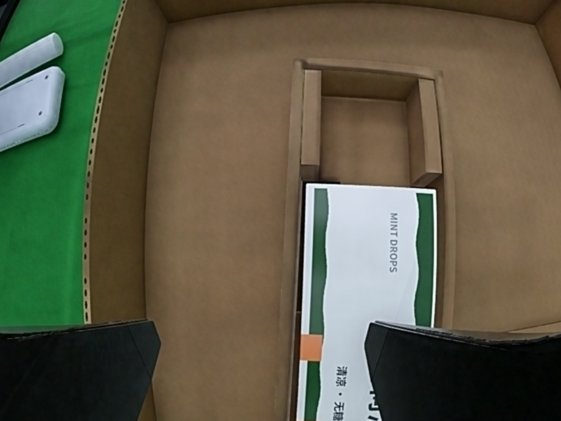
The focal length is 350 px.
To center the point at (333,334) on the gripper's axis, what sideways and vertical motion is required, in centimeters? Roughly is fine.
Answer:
right: 3 cm; down: 3 cm
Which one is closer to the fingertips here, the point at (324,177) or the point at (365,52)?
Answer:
the point at (324,177)
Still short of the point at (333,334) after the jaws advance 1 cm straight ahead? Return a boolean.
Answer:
true
